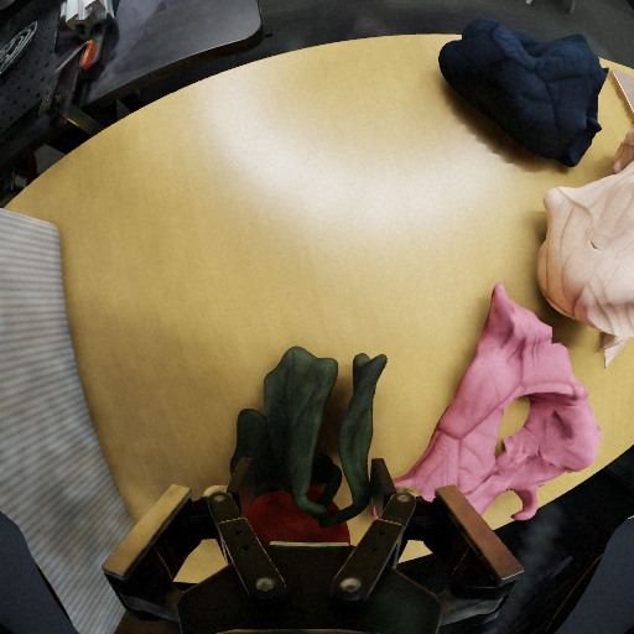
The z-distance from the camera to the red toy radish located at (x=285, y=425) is 17.1 cm.
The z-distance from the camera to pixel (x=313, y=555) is 8.9 cm.
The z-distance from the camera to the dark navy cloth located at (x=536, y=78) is 12.4 cm.
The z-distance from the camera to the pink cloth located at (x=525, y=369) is 17.4 cm.
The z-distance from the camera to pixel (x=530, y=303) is 20.0 cm.
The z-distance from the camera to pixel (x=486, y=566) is 7.0 cm.
